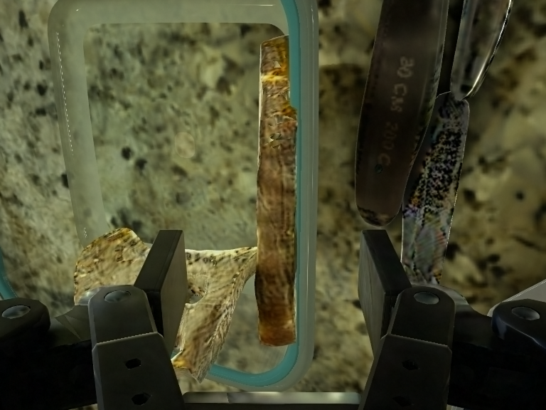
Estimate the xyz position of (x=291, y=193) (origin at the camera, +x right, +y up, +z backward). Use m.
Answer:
(0.006, 0.003, -0.162)

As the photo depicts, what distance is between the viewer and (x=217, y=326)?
0.736 feet

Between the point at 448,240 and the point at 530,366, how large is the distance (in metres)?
0.122

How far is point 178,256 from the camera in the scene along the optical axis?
0.486 ft

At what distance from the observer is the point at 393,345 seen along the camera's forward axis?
0.092 meters

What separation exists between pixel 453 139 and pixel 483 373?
119 millimetres

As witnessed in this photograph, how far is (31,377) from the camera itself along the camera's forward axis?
11.0 centimetres

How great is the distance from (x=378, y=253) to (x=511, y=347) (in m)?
0.042

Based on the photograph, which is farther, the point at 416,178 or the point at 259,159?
the point at 416,178

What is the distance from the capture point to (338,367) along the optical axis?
27.1cm

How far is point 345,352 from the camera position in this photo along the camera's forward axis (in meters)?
0.266

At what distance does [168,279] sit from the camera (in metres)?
0.133

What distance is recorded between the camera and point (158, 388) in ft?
0.266

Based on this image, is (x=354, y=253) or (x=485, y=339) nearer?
(x=485, y=339)

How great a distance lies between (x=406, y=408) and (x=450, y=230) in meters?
0.159

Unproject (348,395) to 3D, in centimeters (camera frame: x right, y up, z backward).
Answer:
(1.2, -3.1, -9.0)

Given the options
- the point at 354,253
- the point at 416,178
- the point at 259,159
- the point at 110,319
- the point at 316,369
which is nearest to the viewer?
the point at 110,319
